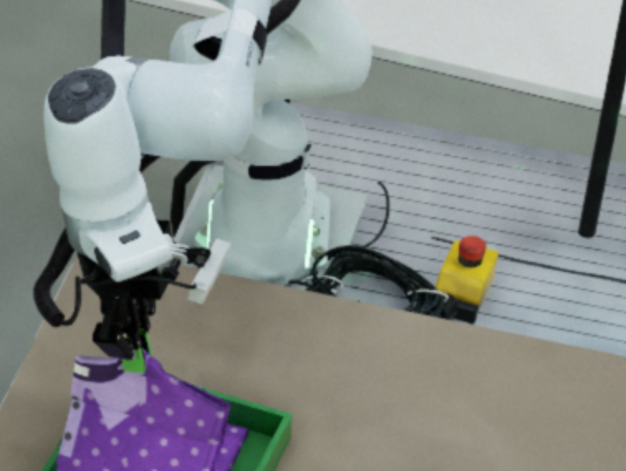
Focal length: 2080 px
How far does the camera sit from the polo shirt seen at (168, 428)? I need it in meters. 2.26m.
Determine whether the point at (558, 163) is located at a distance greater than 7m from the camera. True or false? False.
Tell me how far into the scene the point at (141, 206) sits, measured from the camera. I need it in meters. 2.08m.
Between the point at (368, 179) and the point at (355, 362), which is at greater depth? The point at (368, 179).
